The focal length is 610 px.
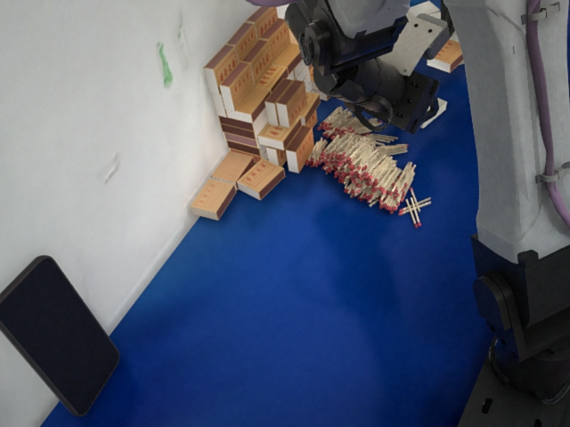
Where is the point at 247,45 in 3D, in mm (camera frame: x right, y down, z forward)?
(-47, -206, 755)

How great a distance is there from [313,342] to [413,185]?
242mm

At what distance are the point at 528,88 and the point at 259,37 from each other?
0.47 m

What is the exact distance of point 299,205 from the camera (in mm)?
740

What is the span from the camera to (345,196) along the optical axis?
74.1cm

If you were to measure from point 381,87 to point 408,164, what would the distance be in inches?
4.78

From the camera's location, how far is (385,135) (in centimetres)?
80.1

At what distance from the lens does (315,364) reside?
23.47 inches

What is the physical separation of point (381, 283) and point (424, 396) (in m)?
0.13

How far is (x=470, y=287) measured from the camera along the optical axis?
0.63 m

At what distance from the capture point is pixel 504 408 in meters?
0.50

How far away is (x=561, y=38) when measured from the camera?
1.199 feet

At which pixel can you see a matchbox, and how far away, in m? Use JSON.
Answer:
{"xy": [245, 133], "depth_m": 0.764}

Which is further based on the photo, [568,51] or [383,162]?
[568,51]

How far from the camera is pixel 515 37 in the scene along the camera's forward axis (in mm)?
354

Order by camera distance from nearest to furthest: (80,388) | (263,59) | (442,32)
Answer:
1. (80,388)
2. (442,32)
3. (263,59)

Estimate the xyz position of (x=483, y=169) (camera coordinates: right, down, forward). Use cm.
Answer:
(13.9, -3.1, 42.9)

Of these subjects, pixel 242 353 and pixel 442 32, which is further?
pixel 442 32
